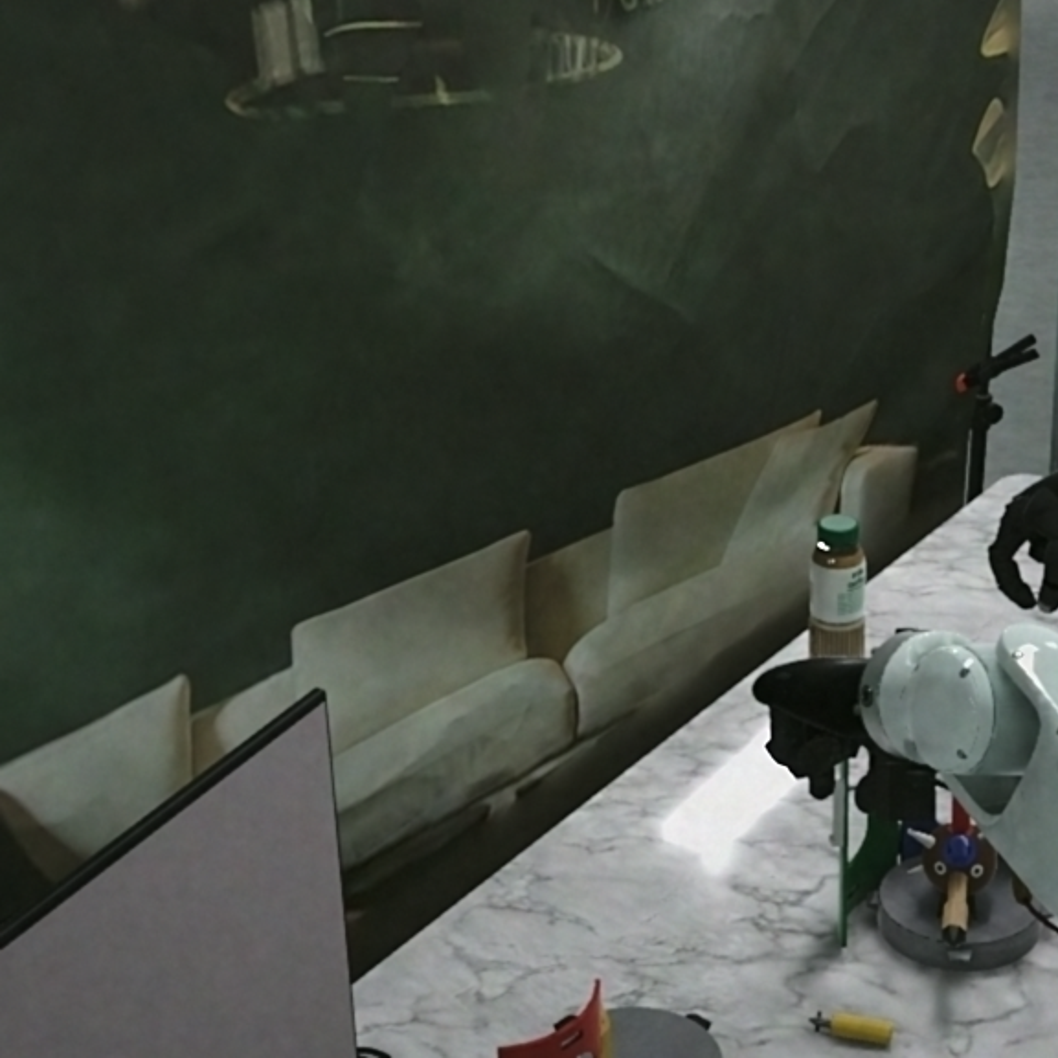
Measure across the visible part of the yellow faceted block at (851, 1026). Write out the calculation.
Real size ~ 6.5 cm
Endpoints: (808, 1019), (892, 1033)
Size in pixels = sqrt((892 - 808)**2 + (1033 - 1019)**2) = 85 px
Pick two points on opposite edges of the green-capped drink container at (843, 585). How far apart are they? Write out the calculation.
Real size ~ 5.1 cm
Endpoints: (810, 585), (865, 585)
Size in pixels = 865 - 810 = 55 px
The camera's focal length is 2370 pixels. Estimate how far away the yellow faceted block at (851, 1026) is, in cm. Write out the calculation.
Depth = focal length * real size / size in pixels = 2370 * 6.5 / 85 = 181.2 cm
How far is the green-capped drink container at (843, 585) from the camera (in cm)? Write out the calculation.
Depth = focal length * real size / size in pixels = 2370 * 5.1 / 55 = 219.8 cm
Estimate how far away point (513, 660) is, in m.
2.35
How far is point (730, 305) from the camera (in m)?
2.38
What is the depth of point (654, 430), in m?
2.38
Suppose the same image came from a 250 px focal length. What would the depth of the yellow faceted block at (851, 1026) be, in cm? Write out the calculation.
Depth = focal length * real size / size in pixels = 250 * 6.5 / 85 = 19.1 cm
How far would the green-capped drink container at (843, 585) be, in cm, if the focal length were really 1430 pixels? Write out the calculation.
Depth = focal length * real size / size in pixels = 1430 * 5.1 / 55 = 132.6 cm
